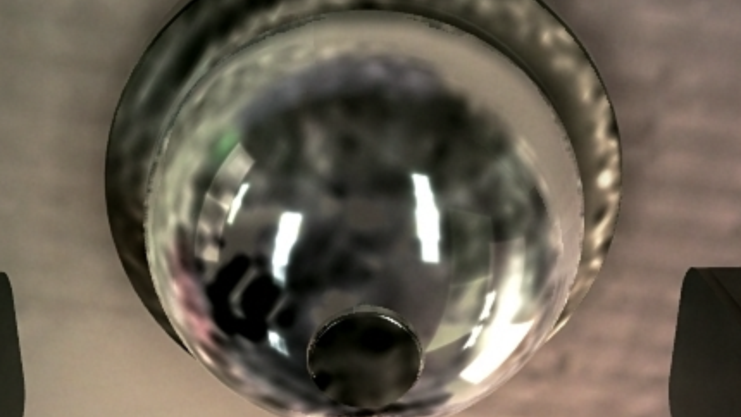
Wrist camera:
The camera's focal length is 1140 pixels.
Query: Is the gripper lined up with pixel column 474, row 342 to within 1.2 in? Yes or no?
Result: yes
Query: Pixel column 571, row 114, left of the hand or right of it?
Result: right
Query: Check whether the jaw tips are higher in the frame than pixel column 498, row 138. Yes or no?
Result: no
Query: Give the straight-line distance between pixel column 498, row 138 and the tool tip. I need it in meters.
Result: 0.032 m
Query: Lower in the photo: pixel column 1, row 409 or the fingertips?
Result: pixel column 1, row 409
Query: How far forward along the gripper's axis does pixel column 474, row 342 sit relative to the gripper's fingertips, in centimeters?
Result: 0.7 cm
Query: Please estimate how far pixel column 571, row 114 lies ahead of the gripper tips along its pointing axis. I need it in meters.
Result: 0.033 m
